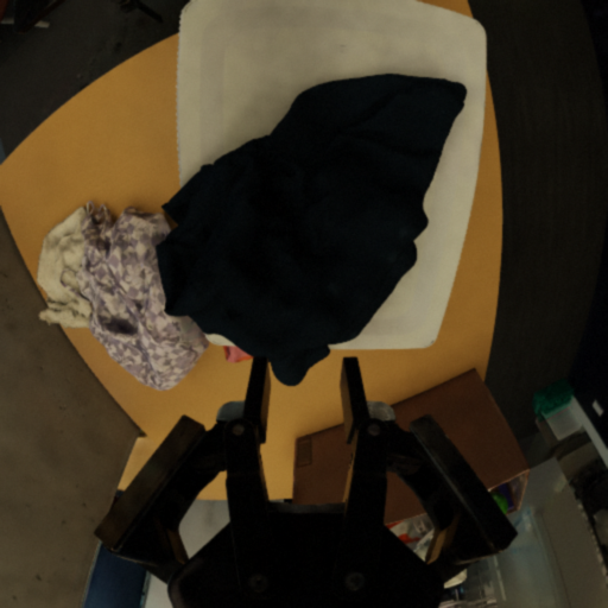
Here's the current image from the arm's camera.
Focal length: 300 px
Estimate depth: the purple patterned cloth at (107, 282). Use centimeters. 35 cm
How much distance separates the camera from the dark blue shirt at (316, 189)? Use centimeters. 20 cm
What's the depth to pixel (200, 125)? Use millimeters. 211 mm
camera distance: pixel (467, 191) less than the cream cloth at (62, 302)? Yes
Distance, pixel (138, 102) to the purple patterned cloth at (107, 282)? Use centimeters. 26 cm
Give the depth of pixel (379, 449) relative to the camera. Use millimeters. 96 mm
